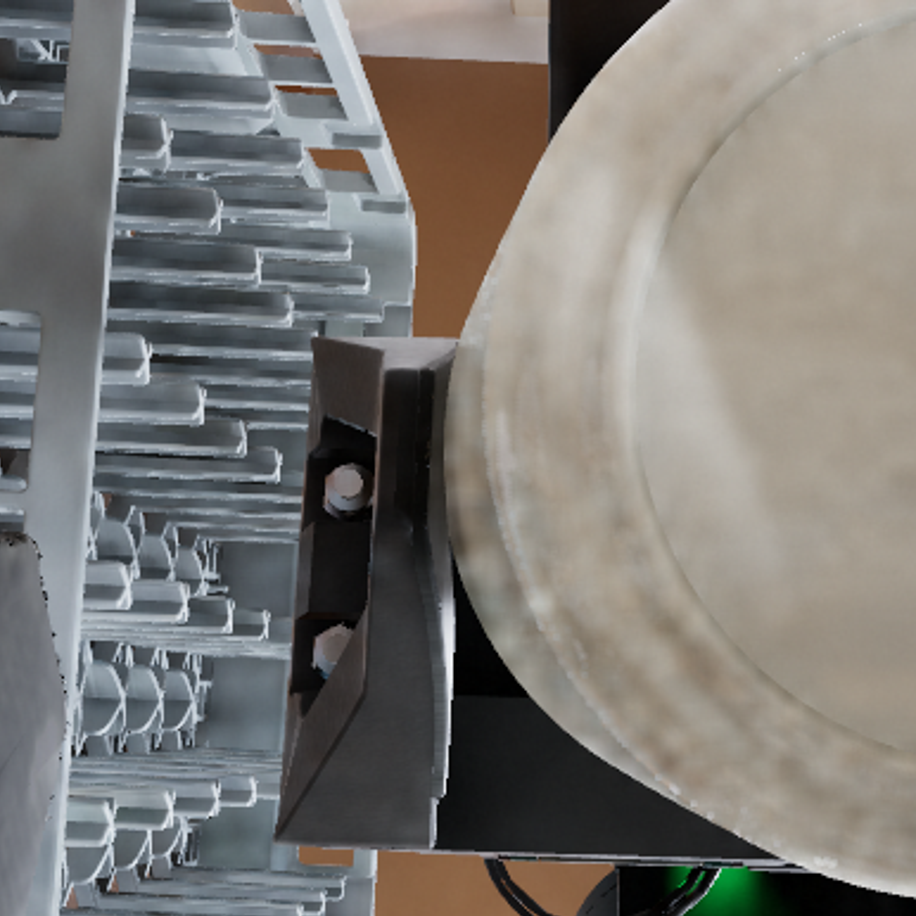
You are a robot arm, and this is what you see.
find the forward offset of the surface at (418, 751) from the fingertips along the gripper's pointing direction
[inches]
about 2.5 in
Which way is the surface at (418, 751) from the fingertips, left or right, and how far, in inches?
left: 1.2 in
